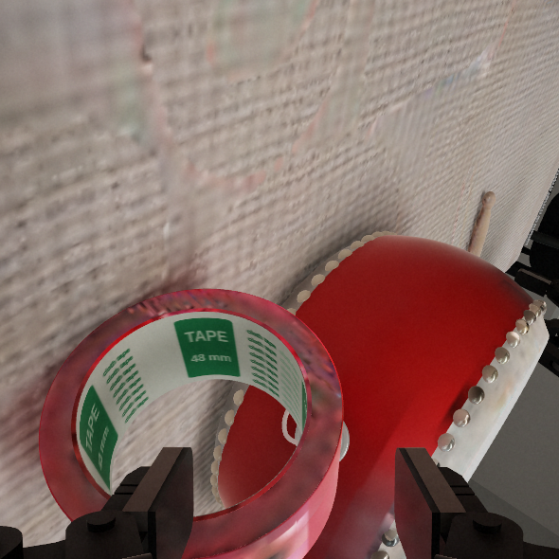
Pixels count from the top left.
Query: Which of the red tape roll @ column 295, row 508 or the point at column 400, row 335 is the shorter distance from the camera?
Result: red tape roll @ column 295, row 508
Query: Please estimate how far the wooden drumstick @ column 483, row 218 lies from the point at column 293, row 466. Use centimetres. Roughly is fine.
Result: 50
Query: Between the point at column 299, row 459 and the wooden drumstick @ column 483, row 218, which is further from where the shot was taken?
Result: wooden drumstick @ column 483, row 218
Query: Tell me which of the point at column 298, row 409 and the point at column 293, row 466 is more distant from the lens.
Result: point at column 298, row 409
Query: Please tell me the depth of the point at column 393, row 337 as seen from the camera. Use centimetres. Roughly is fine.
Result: 29
